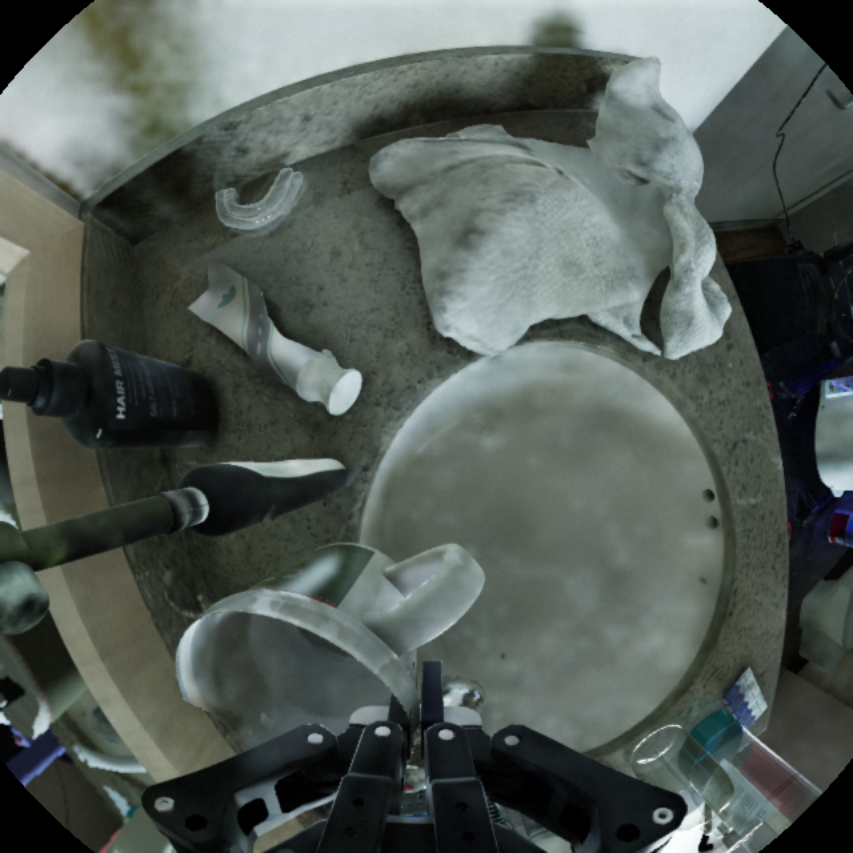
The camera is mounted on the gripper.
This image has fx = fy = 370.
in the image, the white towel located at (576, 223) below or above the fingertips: Above
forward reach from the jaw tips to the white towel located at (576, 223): 0.074m
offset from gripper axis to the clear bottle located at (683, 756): Right by 0.254m; down by 0.220m
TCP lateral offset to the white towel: Right by 0.101m
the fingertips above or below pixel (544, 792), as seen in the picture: Above
